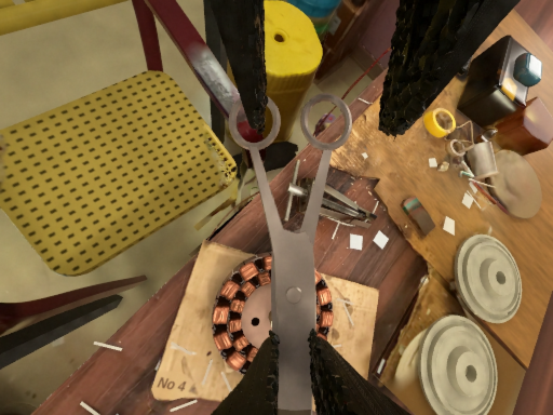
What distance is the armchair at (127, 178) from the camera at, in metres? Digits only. 0.515
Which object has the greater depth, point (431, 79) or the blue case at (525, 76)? blue case at (525, 76)
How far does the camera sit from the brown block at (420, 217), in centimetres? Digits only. 33.2
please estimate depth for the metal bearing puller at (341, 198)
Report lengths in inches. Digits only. 11.7
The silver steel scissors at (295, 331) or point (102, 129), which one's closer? silver steel scissors at (295, 331)
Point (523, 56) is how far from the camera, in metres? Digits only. 0.367
